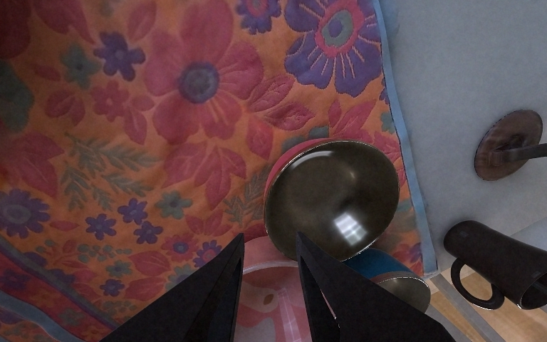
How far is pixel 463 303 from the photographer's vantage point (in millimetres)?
422

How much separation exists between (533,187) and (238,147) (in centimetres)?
46.8

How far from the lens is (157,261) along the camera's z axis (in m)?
0.209

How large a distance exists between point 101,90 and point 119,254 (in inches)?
7.11

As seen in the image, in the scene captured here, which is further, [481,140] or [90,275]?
[481,140]

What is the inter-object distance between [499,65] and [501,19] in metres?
0.046

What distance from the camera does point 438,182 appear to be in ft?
0.780

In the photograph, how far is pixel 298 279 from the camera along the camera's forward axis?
0.764ft

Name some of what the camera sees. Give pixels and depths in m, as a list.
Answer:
- metal bowl (307,192): 0.190 m
- dark mug (523,284): 0.191 m
- phone stand (493,159): 0.226 m

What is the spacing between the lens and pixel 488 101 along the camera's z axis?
207 mm

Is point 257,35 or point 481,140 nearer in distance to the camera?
point 257,35

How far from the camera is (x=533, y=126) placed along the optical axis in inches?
8.87

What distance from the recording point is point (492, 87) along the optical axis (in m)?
0.202

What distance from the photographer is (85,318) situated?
21.7 cm

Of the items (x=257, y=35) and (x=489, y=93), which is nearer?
(x=257, y=35)

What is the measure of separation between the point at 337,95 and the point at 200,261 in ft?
0.836

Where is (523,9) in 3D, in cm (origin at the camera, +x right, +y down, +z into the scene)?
(26.7, -17.2, 17.7)

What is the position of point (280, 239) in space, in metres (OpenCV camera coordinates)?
(0.007, 0.067, 0.163)
